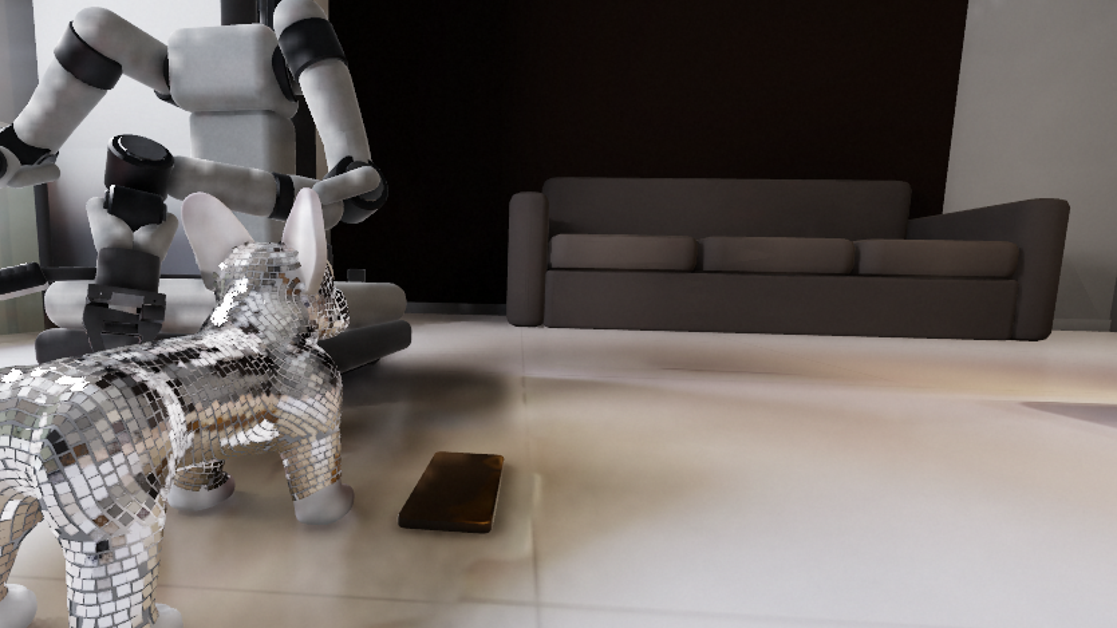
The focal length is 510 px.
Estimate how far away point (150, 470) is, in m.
0.244
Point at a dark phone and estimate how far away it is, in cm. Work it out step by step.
Pixel: (437, 505)
Opposite edges: (414, 488), (498, 494)
Span in pixels = √((498 − 414)² + (494 − 488)²) = 84 px
Physical span ≈ 7.4 cm
Depth = focal length × physical span / span in pixels = 510 × 7.4 / 84 = 44.9 cm
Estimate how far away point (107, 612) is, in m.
0.222
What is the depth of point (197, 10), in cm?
160.2
